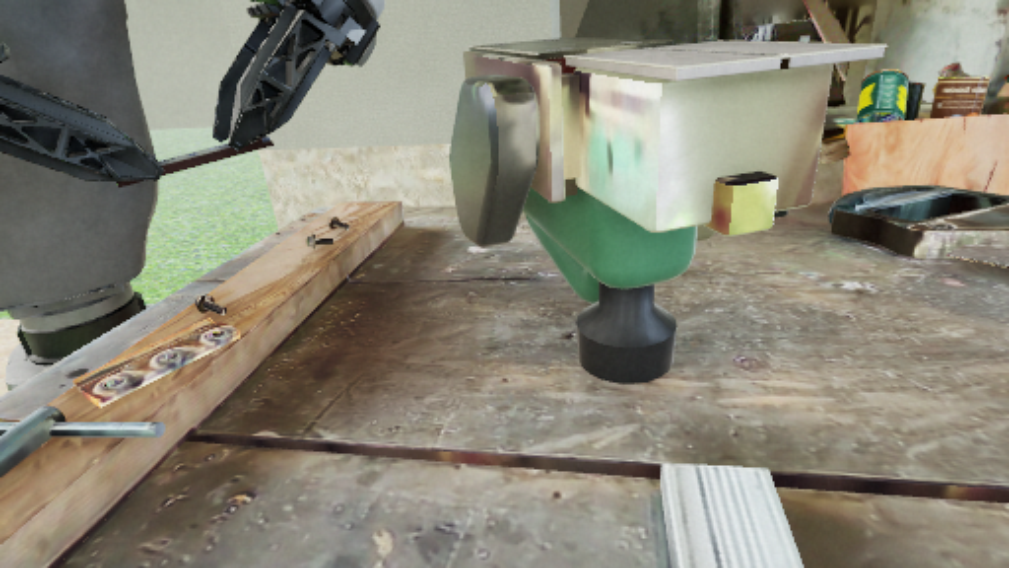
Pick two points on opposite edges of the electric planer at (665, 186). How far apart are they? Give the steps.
Actual span ≈ 15.5 cm
Edges: (662, 374), (669, 39)
Span in the image = √((669 - 662)² + (374 - 39)²) = 335 px
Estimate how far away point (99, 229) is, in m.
0.442
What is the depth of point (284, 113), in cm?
29.9
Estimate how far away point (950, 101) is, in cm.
123.4
